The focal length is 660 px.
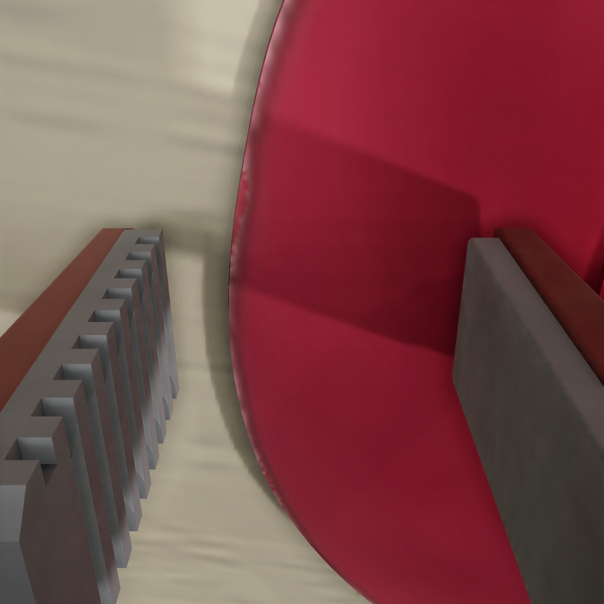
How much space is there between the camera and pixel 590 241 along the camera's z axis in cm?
7.4

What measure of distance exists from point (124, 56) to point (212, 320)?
3.4 centimetres

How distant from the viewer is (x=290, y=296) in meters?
0.08

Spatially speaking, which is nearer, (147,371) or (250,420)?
(147,371)

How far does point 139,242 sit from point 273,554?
0.07 meters

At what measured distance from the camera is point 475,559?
9.5 cm

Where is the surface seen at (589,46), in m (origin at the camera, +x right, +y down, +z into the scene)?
(0.030, -0.026, 0.069)

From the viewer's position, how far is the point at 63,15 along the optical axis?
2.77 inches

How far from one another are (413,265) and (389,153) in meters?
0.01

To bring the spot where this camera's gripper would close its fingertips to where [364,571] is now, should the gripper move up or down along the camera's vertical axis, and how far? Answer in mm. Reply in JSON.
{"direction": "down", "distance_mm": 40}

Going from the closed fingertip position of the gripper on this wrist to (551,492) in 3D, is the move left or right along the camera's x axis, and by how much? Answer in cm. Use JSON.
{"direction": "right", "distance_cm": 1.6}

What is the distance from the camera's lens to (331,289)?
8.1 centimetres

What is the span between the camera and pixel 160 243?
0.07 m

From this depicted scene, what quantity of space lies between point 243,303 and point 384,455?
0.093 ft

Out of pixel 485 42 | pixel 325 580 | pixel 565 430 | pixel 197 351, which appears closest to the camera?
pixel 565 430

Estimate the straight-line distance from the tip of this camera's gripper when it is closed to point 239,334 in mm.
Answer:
14

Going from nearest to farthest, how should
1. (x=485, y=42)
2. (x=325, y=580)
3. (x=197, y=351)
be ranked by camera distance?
(x=485, y=42), (x=197, y=351), (x=325, y=580)

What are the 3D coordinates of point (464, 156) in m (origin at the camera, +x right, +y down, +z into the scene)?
(0.018, -0.016, 0.074)

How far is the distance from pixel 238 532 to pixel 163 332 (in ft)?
0.17

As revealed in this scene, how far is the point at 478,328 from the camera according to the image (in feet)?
0.22

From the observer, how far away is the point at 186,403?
0.09m

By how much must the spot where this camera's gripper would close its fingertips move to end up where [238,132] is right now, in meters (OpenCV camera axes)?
(-0.009, -0.021, 0.004)

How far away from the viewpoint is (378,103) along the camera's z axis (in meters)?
0.07

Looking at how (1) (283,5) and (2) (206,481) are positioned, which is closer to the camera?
(1) (283,5)

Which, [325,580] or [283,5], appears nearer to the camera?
[283,5]

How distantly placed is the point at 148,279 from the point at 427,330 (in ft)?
0.12

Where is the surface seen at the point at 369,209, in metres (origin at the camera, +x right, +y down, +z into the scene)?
(0.008, -0.011, 0.077)
